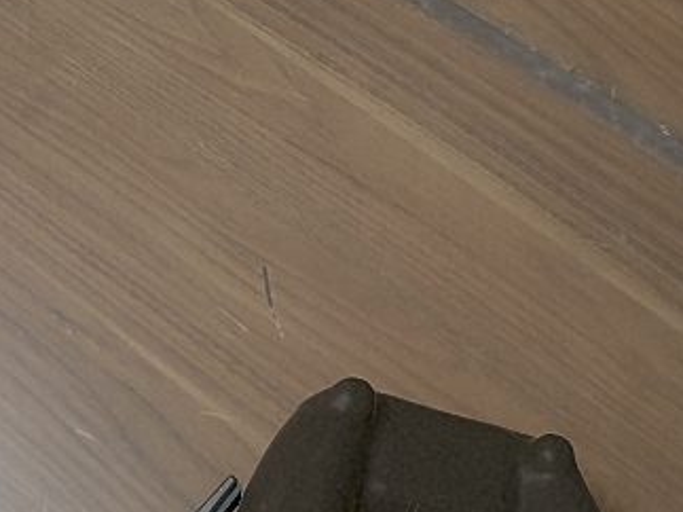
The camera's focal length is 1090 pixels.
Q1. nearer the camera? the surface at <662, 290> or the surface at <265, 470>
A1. Weighing the surface at <662, 290> against the surface at <265, 470> for camera distance, the nearer is the surface at <265, 470>.

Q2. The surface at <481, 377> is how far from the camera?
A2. By my estimate, the surface at <481, 377> is 53.0 cm from the camera.

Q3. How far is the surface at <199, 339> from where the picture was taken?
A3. Relative to the camera, the surface at <199, 339> sits at a depth of 53.3 cm.

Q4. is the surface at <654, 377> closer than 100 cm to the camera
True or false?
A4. true

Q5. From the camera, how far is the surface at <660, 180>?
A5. From where the picture was taken, the surface at <660, 180> is about 57.6 cm away.

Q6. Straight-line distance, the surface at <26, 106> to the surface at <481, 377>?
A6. Going straight from the surface at <26, 106> to the surface at <481, 377> covers 27.6 cm.

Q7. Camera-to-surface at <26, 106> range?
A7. By my estimate, the surface at <26, 106> is 58.0 cm from the camera.

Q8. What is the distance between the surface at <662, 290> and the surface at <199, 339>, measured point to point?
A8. Going straight from the surface at <662, 290> to the surface at <199, 339> covers 23.4 cm.

